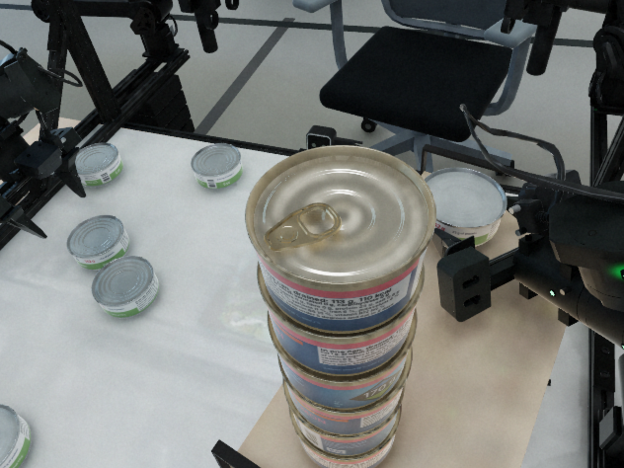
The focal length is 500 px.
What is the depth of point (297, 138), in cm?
221.6
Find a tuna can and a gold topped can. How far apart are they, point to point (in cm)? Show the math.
Tuna can: pixel (218, 166), depth ≈ 84.2 cm
Gold topped can: pixel (309, 212), depth ≈ 23.5 cm
Offset in the image plane ≈ 15.7 cm
Depth offset = 84.2 - 23.5 = 60.7 cm
Straight-line distance = √(offset in the image plane² + depth offset²) = √(15.7² + 60.7²) = 62.7 cm
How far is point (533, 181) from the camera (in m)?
0.33
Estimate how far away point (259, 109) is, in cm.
240.5
